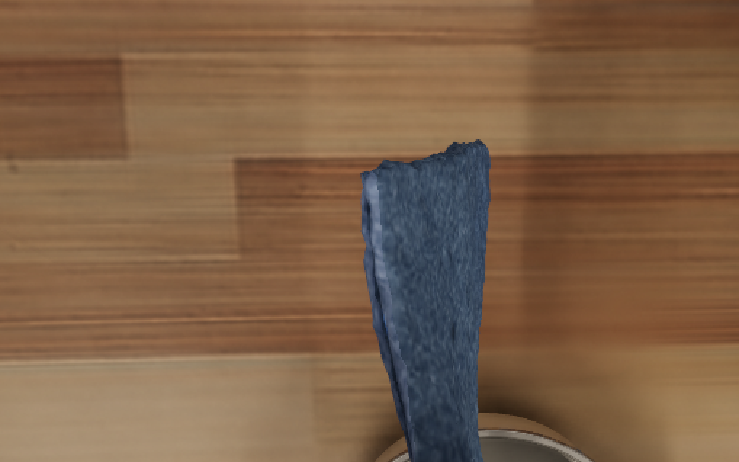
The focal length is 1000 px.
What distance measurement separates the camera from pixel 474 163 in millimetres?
202

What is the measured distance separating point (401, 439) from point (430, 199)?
0.545 feet

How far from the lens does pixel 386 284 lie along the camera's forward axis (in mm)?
147

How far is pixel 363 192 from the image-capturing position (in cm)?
14.8

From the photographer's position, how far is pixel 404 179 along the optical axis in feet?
0.497

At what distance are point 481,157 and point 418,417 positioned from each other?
0.288 ft

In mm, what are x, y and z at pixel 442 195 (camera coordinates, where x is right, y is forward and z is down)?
(12, 166, -6)

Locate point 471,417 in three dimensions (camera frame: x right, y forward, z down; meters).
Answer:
(0.017, 0.161, 0.030)

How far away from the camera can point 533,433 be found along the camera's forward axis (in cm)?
28.3

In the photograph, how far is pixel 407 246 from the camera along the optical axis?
151 mm

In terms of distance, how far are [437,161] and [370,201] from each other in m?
0.023

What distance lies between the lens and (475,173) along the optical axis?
0.209 metres

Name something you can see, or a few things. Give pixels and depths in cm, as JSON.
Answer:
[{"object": "blue cloth", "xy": [443, 207], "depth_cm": 16.5}]

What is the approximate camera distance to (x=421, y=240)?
155 millimetres
